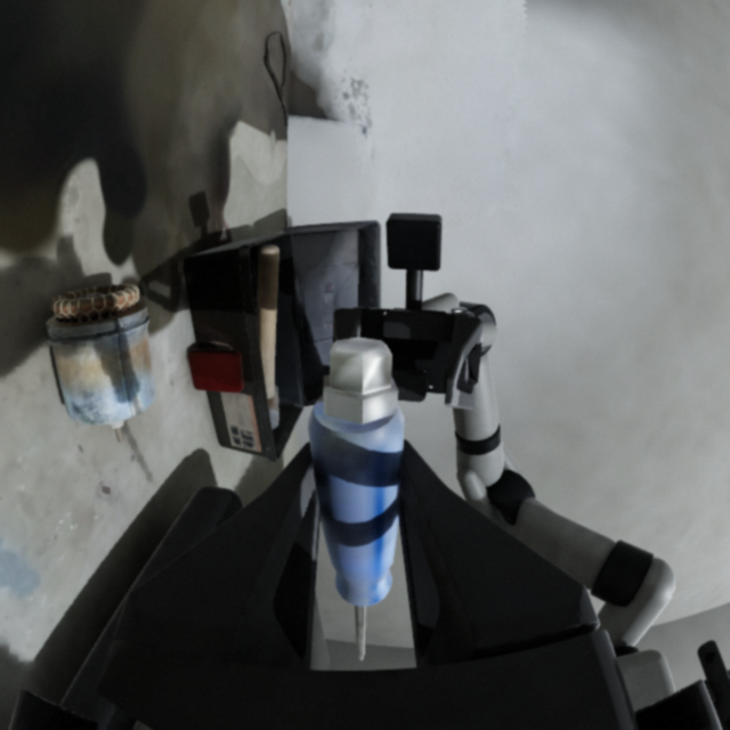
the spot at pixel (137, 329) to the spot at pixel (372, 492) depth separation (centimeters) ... 16.0
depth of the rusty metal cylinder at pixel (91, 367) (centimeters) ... 23.2
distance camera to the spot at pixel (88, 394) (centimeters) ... 23.6
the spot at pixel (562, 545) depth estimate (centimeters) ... 42.9
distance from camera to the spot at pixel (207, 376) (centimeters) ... 48.5
